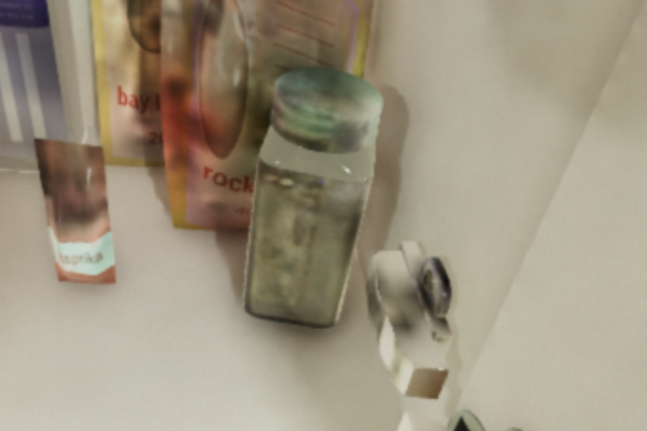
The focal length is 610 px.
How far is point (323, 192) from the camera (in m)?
0.247
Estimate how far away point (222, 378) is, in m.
0.270
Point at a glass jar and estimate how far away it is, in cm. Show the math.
Position in the image: (300, 255)
Edges: (250, 221), (358, 237)
Size in the image = sqrt((358 - 250)^2 + (237 - 221)^2) = 109 px
Actual size ≈ 4.7 cm
Distance from the camera = focal length * actual size / size in the image = 610 * 4.7 / 109 = 26.3 cm
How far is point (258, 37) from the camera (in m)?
0.277
